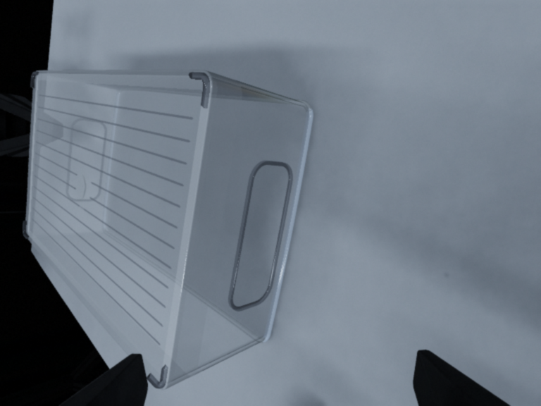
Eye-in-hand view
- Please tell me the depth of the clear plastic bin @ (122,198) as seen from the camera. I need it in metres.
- It's roughly 0.191 m from the lens.
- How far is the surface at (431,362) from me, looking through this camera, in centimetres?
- Approximately 8.9 cm.
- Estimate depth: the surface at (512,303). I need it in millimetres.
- Approximately 136 mm.
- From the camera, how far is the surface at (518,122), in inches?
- It's about 5.3 in away.
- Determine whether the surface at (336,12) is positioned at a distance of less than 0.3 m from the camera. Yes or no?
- yes
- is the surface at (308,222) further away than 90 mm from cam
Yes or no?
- yes
